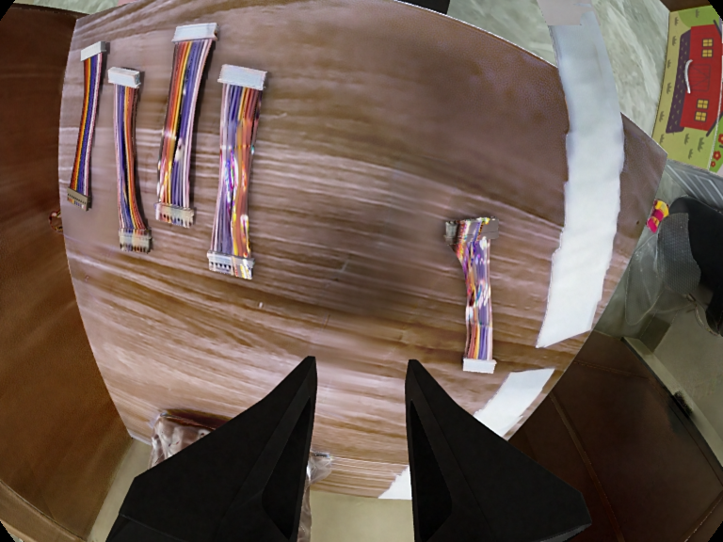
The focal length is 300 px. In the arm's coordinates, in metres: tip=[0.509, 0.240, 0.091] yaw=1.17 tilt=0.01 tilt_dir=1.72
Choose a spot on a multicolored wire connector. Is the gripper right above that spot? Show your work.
Multicolored wire connector: pixel (123, 101)
Spot straight below the gripper: (363, 285)
Offset right in the picture ≈ -0.135 m
Offset up in the picture ≈ 0.112 m
Picture right, in the arm's axes = (cos(yaw), sin(yaw)) = (cos(1.17), sin(1.17)) = (0.390, 0.921)
Picture up, in the arm's axes = (-sin(yaw), cos(yaw)) = (-0.921, 0.390)
Move = offset right × picture right + offset up × picture up = -0.135 × (0.390, 0.921) + 0.112 × (-0.921, 0.390) = (-0.156, -0.081) m
Target = tip + move = (0.509, 0.240) + (-0.156, -0.081) = (0.353, 0.159) m
Distance to move = √((-0.156)² + (-0.081)²) = 0.176 m
Lined up (within 0.02 m)? 0.176 ≥ 0.02, so no
